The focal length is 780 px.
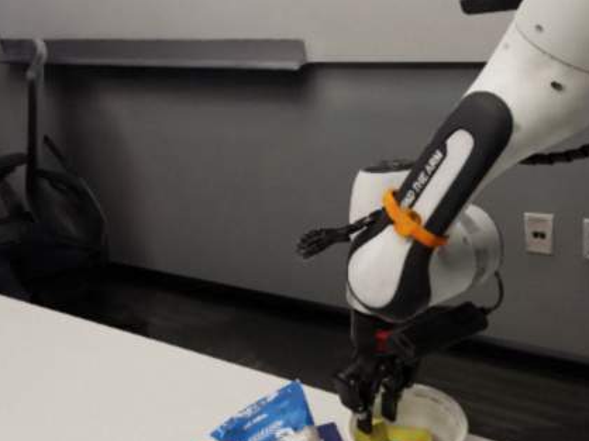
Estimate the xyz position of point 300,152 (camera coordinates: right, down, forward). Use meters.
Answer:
(0.017, -0.205, 2.388)

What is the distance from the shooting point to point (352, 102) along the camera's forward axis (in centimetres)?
221.0

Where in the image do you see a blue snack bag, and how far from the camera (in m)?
(292, 413), 0.987 m

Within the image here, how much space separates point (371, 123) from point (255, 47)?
390mm

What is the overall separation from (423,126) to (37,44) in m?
1.182

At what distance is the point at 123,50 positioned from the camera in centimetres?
248.0

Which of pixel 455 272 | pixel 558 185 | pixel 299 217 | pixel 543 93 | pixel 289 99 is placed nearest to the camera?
pixel 543 93

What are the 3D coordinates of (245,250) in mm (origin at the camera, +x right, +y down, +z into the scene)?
(-170, 102, 2714)

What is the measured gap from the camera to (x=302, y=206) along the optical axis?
8.166ft

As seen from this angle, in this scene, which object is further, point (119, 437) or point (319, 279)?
point (319, 279)

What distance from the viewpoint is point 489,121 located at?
2.274ft

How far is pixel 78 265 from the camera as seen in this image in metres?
2.363

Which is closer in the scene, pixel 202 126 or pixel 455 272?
pixel 455 272

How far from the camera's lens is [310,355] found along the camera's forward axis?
2532mm

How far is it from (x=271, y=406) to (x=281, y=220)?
5.183ft

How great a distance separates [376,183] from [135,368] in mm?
635

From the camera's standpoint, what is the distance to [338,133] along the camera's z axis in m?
2.284

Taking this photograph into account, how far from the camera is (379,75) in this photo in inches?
83.82
